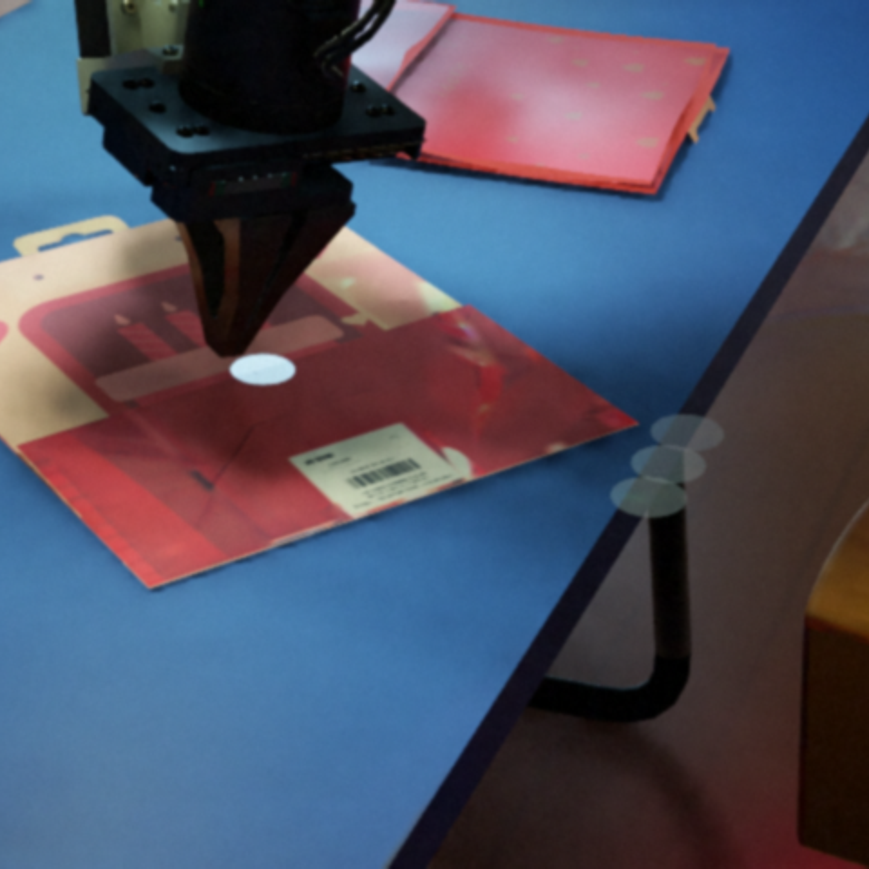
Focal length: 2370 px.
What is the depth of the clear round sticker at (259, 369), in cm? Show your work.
Real span ~ 2.4 cm
Opposite edges: (230, 369), (295, 369)
Apparent span = 295 - 230 = 65 px
Distance from the camera = focal length * real span / apparent span = 2370 * 2.4 / 65 = 87.5 cm
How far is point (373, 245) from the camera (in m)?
0.971
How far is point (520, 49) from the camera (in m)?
1.148
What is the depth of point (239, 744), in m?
0.685
